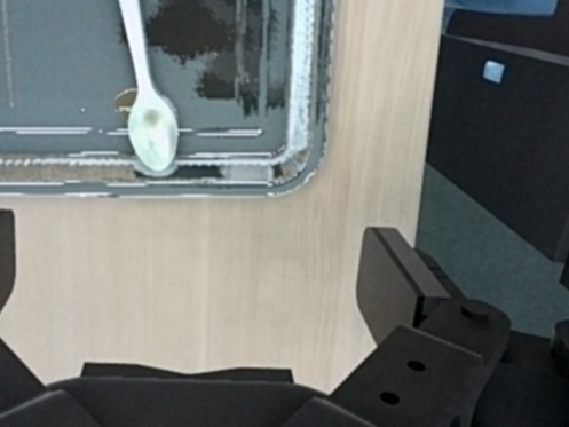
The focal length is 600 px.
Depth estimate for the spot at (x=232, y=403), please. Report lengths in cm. 8.5
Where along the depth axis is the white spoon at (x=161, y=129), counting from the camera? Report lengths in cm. 38.6
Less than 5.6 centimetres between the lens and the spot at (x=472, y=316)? no
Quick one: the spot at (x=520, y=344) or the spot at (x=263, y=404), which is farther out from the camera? spot at (x=520, y=344)
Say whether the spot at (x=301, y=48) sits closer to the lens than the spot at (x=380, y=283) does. no
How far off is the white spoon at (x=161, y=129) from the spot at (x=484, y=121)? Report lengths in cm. 33.4
